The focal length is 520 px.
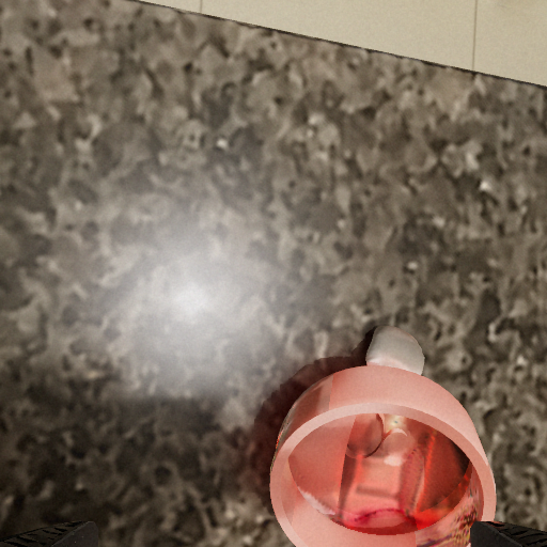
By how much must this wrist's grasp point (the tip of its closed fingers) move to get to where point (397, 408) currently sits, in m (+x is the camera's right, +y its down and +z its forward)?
(0.040, -0.021, 0.027)

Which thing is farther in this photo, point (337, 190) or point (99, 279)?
point (337, 190)

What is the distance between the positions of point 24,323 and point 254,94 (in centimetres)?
14.2

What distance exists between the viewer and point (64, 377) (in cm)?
21.5

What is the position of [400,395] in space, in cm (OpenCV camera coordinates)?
(4.4, 4.3, 18.2)

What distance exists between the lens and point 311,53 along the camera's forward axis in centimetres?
24.7

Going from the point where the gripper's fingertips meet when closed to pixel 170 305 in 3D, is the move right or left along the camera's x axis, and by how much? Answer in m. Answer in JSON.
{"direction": "left", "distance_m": 0.048}

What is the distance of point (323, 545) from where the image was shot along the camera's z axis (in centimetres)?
20.9

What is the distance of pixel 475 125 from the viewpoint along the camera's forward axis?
265 mm

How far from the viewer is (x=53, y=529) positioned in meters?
0.120

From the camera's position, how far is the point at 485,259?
263 mm

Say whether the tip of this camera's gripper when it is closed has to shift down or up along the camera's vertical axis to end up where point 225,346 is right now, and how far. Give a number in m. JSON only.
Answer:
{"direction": "up", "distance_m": 0.035}

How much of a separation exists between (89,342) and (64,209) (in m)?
0.057

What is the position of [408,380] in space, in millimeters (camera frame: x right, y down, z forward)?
(50, 40, 194)

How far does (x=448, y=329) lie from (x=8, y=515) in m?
0.211

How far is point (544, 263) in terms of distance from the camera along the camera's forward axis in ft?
0.889

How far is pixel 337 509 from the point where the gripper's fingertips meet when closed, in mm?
95

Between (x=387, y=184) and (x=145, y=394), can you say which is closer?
(x=145, y=394)

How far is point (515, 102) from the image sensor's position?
0.271 metres

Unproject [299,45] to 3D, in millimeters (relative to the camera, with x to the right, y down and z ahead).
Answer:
(12, -108, 246)

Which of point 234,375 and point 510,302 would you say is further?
point 510,302

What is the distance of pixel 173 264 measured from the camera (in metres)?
0.228

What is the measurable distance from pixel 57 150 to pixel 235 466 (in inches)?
6.17

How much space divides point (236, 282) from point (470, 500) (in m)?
0.129

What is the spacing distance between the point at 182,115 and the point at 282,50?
0.058 metres
